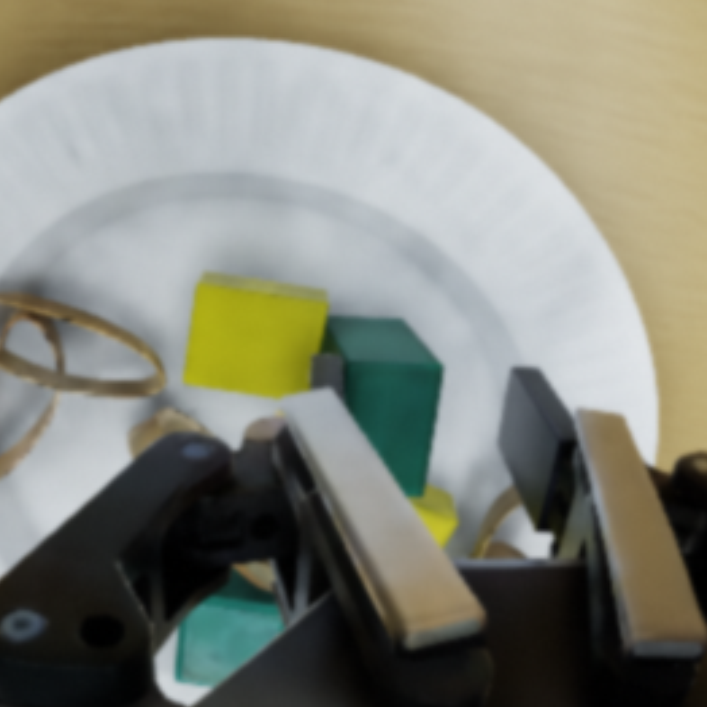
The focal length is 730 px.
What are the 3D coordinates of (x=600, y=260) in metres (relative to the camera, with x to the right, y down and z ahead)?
(0.058, -0.021, 0.163)

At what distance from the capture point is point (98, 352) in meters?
0.188

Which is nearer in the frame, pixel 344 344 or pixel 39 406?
pixel 344 344

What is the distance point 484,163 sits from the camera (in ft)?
0.507

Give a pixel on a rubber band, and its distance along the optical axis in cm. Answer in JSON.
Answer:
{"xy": [22, 303], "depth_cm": 16.7}

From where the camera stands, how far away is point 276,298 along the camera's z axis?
172 millimetres

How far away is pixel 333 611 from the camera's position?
0.288 feet

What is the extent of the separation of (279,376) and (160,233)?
0.047 meters

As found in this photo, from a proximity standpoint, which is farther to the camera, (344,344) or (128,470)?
(344,344)

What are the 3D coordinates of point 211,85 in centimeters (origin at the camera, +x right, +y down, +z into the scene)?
(-2.9, -5.7, 14.5)

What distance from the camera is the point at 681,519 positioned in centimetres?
12.2

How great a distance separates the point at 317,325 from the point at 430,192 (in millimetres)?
41

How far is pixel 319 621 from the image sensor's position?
86 mm

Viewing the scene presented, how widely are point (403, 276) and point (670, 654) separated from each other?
0.419 feet

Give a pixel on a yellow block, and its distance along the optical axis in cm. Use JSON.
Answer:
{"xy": [263, 333], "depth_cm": 17.5}

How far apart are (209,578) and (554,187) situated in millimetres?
108

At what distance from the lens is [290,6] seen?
161 mm

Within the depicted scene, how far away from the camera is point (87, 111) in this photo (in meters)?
0.146
